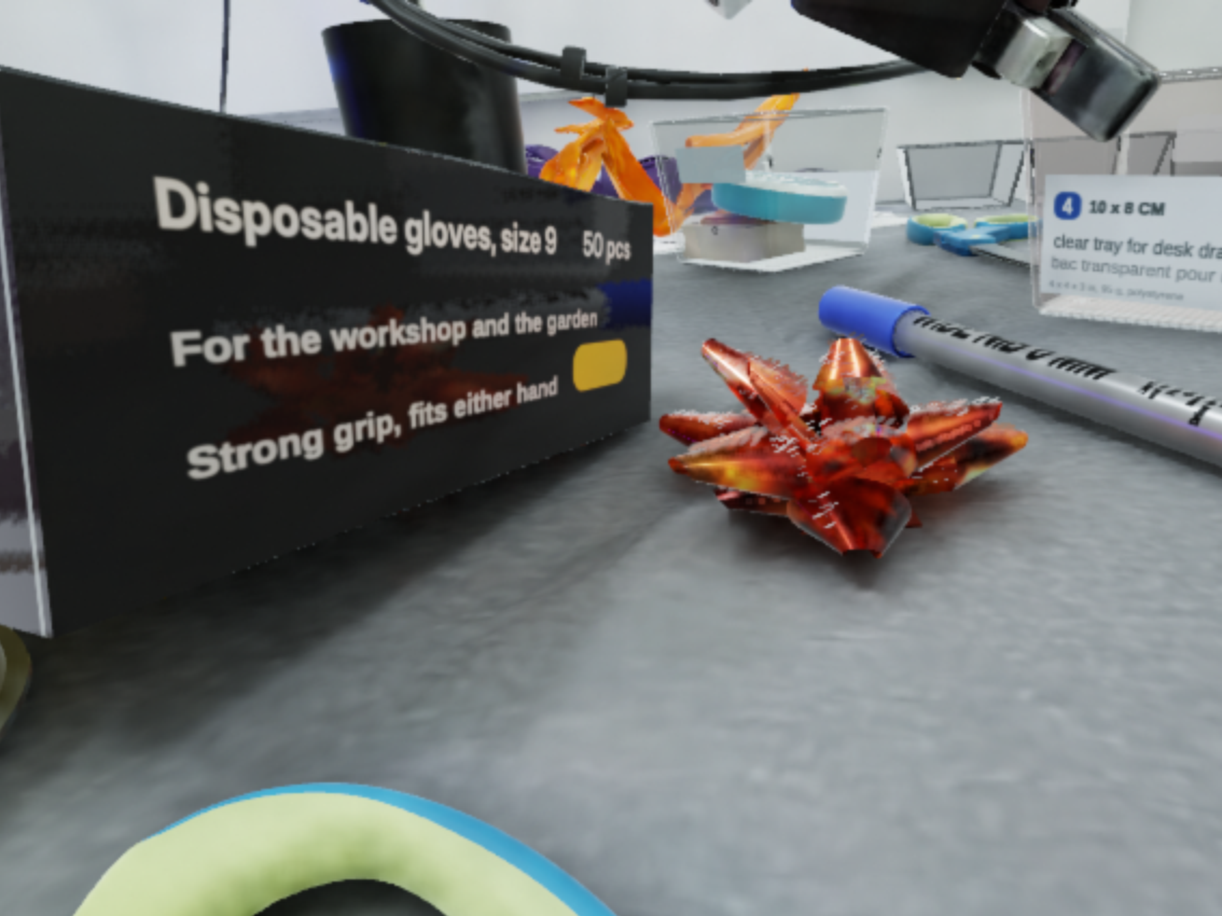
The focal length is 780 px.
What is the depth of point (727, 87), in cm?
24.6
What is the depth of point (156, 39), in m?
0.904
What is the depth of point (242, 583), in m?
0.136
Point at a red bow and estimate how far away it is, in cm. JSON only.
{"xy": [828, 486], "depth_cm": 13.0}
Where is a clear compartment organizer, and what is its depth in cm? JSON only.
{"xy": [981, 182], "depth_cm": 66.6}
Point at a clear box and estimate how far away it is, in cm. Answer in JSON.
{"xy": [783, 203], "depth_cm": 39.0}
